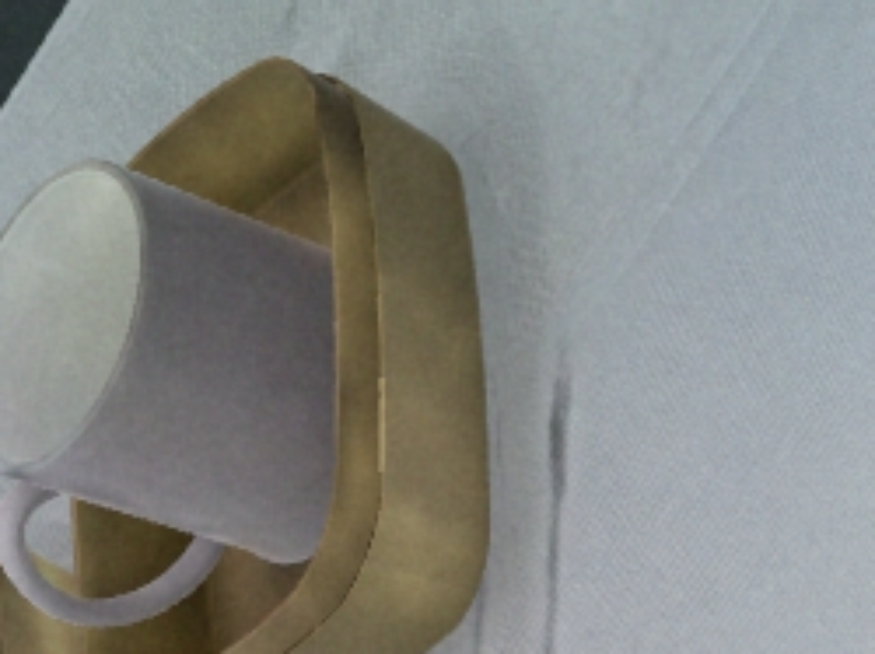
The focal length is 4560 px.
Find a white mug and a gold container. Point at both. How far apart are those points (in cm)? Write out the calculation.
White mug: at (169, 306), depth ≈ 115.3 cm
Gold container: at (432, 393), depth ≈ 118.4 cm
Offset across the image ≈ 6.8 cm
Depth offset = 118.4 − 115.3 = 3.1 cm
Straight-line distance = √(offset across the image² + depth offset²) = √(6.8² + 3.1²) = 7.5 cm
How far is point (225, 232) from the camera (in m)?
1.178
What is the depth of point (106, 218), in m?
1.212
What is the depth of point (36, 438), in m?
1.209
